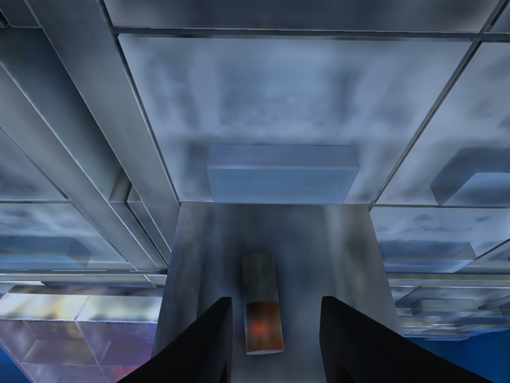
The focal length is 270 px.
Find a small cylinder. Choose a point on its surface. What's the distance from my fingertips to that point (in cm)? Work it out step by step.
Where the fingertips would meet: at (276, 317), depth ≈ 7.3 cm
Small cylinder: at (266, 342), depth ≈ 9.5 cm
Forward = object depth - fingertip depth = 9.5 - 7.3 = 2.2 cm
Right of the fingertips ≈ -0.2 cm
Down from the fingertips ≈ 1.9 cm
Distance = √(forward² + right² + down²) = √(2.2² + (-0.2)² + 1.9²) = 2.9 cm
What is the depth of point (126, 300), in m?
0.150
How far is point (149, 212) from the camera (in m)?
0.093
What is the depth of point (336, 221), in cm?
12.2
